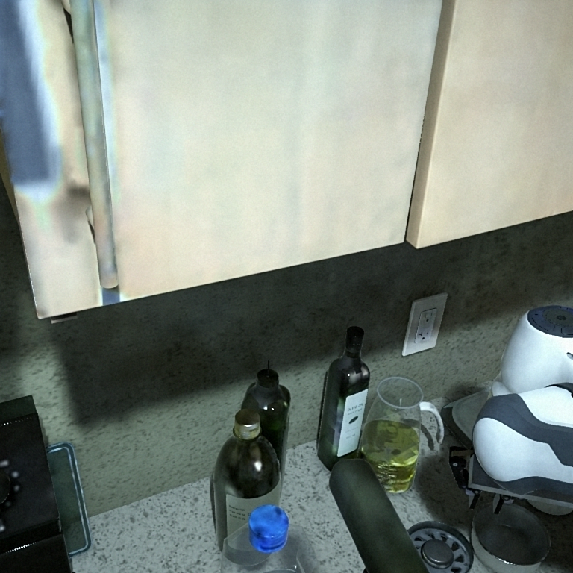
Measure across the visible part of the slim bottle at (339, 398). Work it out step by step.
Physical size ≈ 6.5 cm
Edge pixels: (324, 396), (365, 402)
Size in the image = √((365 − 324)² + (402 − 396)²) = 41 px
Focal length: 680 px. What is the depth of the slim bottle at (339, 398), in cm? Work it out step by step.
Distance = focal length × physical size ÷ size in the image = 680 × 6.5 ÷ 41 = 107.8 cm
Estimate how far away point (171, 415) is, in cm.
99.8
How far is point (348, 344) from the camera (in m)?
1.006
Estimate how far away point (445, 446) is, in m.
1.193
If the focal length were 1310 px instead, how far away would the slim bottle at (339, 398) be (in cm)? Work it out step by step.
Distance = focal length × physical size ÷ size in the image = 1310 × 6.5 ÷ 41 = 207.7 cm
